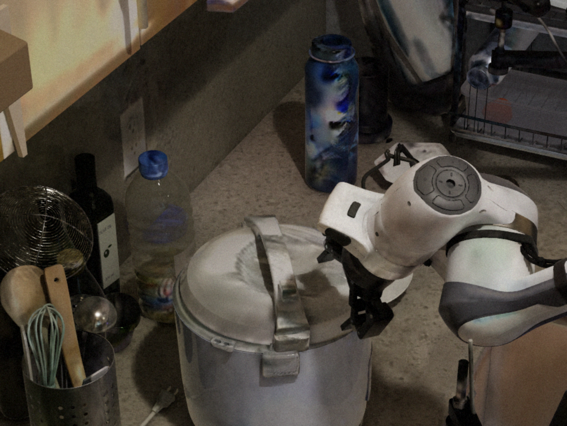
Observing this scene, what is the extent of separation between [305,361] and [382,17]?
1.006 meters

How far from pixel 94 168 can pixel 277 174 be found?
0.540 metres

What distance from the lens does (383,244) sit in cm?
149.3

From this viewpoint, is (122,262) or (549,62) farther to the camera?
(122,262)

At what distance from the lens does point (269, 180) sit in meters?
2.438

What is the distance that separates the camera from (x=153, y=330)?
6.824ft

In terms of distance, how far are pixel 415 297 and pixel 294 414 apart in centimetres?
44.3

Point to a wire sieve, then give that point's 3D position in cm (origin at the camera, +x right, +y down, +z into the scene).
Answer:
(37,187), at (-33.7, -3.5, 184.6)

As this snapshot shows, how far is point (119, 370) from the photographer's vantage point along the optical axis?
200.2 cm

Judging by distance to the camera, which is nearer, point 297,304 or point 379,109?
point 297,304

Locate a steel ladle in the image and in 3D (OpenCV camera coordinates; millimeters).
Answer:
[100,318], at (-241, 139, 1775)

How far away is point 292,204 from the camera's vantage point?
2.371 metres

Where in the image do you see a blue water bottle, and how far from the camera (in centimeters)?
(341,122), 231.7 centimeters

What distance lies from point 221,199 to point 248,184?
6.7cm

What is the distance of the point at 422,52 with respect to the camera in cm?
250.3

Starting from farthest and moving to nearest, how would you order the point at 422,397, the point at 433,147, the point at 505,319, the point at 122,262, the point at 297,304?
the point at 433,147 > the point at 122,262 > the point at 422,397 > the point at 297,304 > the point at 505,319

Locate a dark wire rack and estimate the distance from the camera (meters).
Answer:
(478, 11), 2.361 meters

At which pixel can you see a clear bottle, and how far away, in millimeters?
[165, 247], 2010 millimeters

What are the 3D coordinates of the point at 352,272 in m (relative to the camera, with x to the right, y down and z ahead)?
(0.081, 0.069, 1.579)

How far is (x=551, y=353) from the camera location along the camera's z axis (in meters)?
2.231

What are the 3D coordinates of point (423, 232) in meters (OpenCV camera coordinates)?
(0.149, 0.021, 1.430)

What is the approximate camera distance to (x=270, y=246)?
179.2 centimetres
